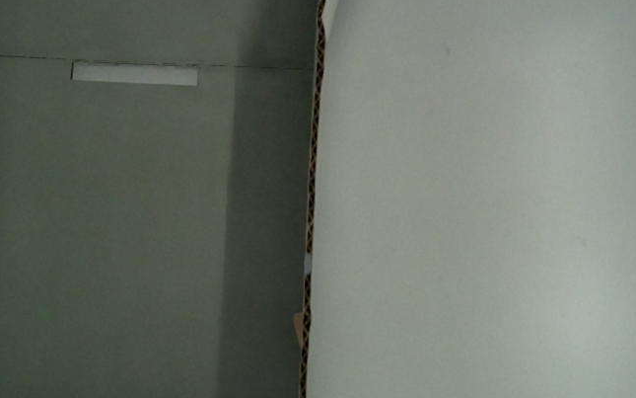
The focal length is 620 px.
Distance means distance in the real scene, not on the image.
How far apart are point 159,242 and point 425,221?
72mm

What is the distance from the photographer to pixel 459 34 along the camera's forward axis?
0.591 ft

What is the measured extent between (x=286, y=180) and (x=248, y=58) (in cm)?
3.5

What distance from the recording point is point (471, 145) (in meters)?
0.175

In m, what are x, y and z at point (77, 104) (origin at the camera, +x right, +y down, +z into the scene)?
(-0.065, -0.026, 0.170)

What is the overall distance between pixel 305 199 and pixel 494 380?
70 mm

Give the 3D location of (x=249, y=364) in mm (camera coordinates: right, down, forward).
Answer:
(-18, 43, 160)

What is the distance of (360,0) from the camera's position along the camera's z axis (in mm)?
181

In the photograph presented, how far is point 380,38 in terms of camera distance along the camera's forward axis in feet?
0.588

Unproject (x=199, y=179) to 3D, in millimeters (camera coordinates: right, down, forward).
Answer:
(-32, -5, 168)

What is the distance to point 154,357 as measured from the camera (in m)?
0.159

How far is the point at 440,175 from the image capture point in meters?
0.173

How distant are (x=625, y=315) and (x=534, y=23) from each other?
8.6cm

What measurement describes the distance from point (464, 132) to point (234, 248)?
0.234 ft

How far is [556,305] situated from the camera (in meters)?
0.168

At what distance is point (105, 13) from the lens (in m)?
0.172

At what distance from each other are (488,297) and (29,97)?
136mm

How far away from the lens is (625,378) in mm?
165
